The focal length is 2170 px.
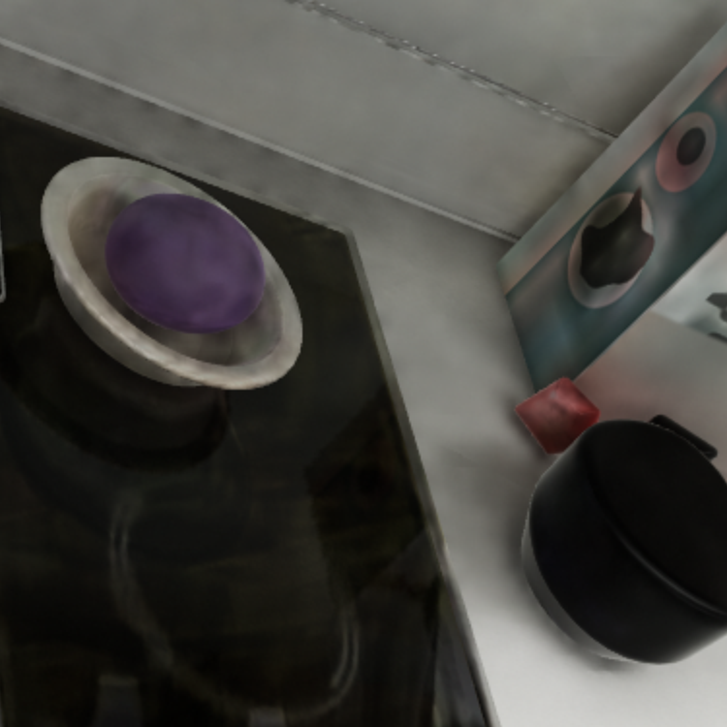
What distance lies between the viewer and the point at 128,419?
1.100 meters

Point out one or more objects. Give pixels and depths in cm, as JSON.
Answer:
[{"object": "black pot", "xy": [611, 534], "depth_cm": 116.3}, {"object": "red toy", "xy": [557, 402], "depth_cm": 131.1}, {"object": "purple ball", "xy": [196, 247], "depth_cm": 112.5}]

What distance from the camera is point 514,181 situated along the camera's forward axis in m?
1.437

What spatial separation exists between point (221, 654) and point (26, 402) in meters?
0.157

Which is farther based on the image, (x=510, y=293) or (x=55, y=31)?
(x=510, y=293)

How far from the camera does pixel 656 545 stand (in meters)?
1.173

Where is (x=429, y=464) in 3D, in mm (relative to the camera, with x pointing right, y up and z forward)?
(38, -58, 1245)

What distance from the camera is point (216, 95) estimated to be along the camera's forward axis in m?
1.327

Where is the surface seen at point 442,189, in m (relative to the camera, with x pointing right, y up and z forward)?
(0.052, 0.115, 1.429)

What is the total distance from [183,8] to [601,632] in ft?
1.425

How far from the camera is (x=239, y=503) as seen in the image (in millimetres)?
1109

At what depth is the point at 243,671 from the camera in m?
1.029

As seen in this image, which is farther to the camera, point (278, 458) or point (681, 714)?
point (681, 714)

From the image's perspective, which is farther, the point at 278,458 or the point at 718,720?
the point at 718,720

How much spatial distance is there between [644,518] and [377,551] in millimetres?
151

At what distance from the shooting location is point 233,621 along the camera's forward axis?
3.438 ft

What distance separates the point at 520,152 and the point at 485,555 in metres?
0.317

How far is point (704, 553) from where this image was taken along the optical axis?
1.199 meters
